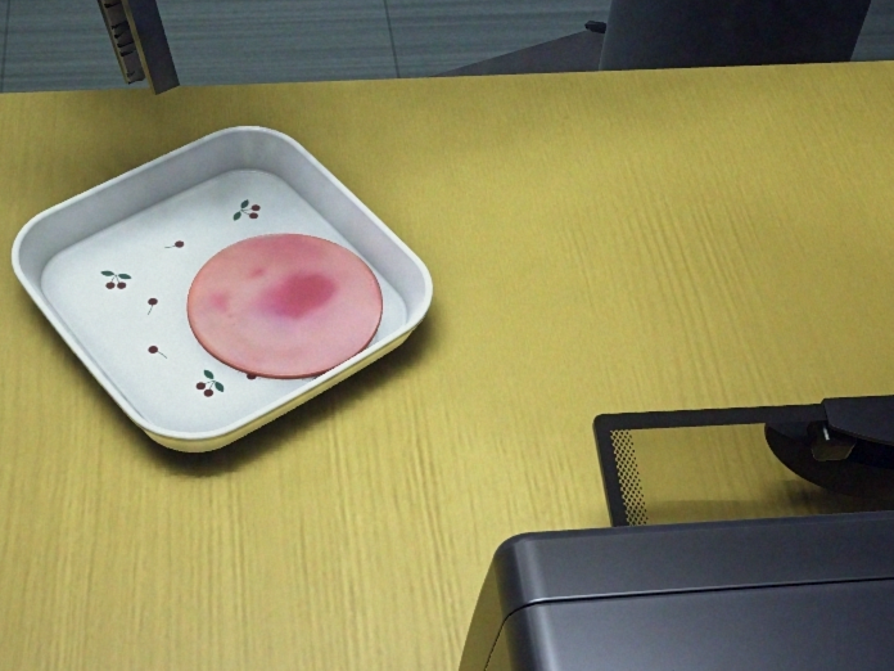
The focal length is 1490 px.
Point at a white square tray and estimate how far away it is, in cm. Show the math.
Pixel: (120, 291)
Endpoints: (79, 360), (359, 200)
Apparent span = √((359 − 79)² + (360 − 200)²) = 322 px
Physical span ≈ 14.6 cm
Distance from the camera = focal length × physical span ÷ apparent span = 1490 × 14.6 ÷ 322 = 67.6 cm
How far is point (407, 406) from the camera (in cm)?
62.0
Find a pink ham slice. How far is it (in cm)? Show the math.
Pixel: (297, 333)
Endpoints: (186, 306), (382, 306)
Apparent span = 382 − 186 = 196 px
Physical span ≈ 8.5 cm
Distance from the camera = focal length × physical span ÷ apparent span = 1490 × 8.5 ÷ 196 = 64.6 cm
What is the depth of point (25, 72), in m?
1.884
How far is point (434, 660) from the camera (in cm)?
54.4
